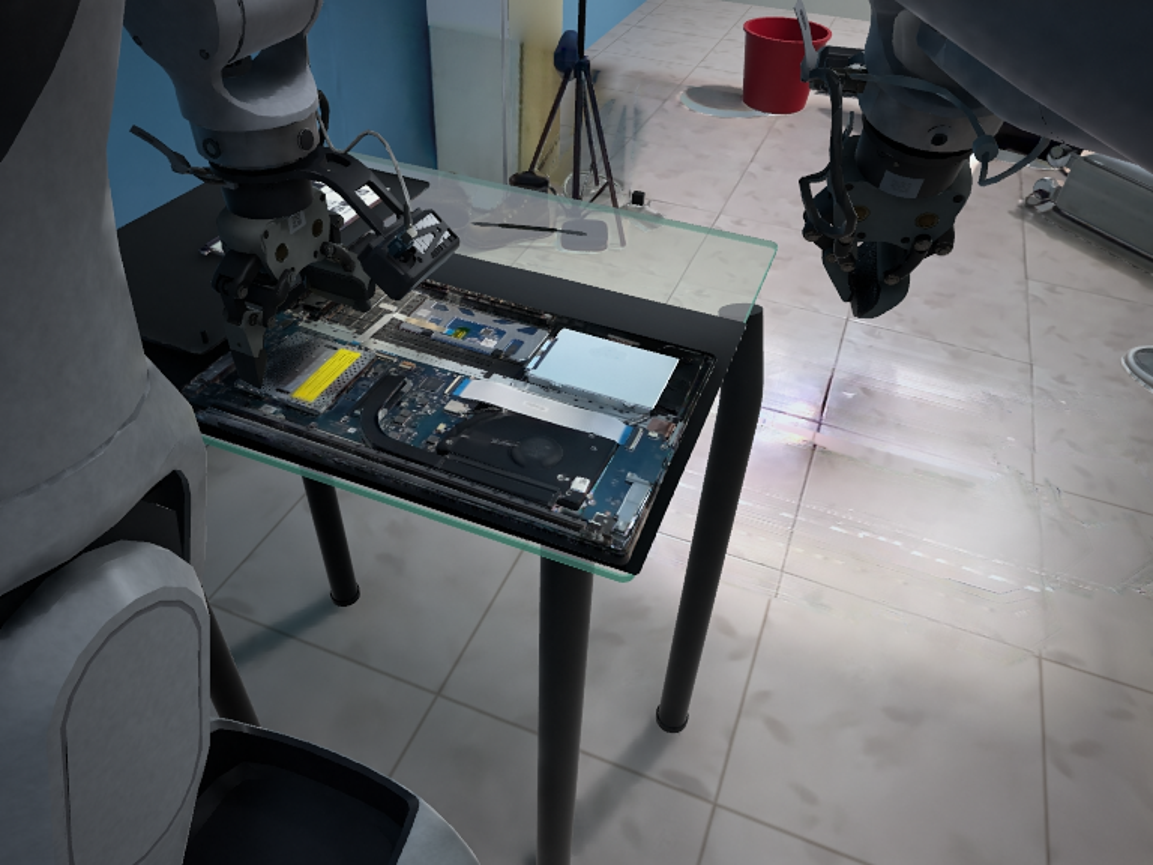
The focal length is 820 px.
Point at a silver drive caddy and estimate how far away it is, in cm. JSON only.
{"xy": [629, 385], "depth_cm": 65.0}
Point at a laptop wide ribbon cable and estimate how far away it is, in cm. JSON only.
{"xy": [598, 427], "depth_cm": 60.8}
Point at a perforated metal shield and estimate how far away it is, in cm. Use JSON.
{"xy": [316, 382], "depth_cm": 63.2}
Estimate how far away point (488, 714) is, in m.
1.270
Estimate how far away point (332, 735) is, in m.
1.235
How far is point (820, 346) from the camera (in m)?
2.051
